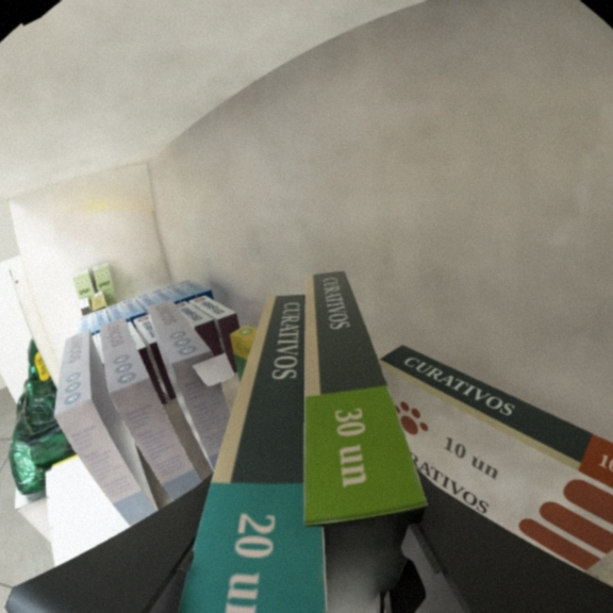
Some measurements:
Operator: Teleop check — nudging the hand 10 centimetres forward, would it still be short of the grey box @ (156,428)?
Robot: No.
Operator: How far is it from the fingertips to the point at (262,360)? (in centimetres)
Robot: About 3.3 centimetres.
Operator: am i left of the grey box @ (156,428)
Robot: No.
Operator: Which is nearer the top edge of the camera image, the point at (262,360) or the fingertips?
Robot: The point at (262,360).
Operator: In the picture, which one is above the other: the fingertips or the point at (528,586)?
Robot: The fingertips.
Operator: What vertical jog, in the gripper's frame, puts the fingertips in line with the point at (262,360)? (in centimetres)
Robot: 2.6 centimetres up.
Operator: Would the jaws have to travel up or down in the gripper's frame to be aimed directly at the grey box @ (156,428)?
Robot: Down.
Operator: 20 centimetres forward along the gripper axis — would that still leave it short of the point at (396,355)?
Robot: No.
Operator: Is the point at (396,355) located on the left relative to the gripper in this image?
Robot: No.
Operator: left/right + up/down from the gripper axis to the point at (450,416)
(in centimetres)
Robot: 5.8 centimetres to the right and 1.3 centimetres down.
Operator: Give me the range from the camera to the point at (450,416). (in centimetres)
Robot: About 12.5 centimetres.
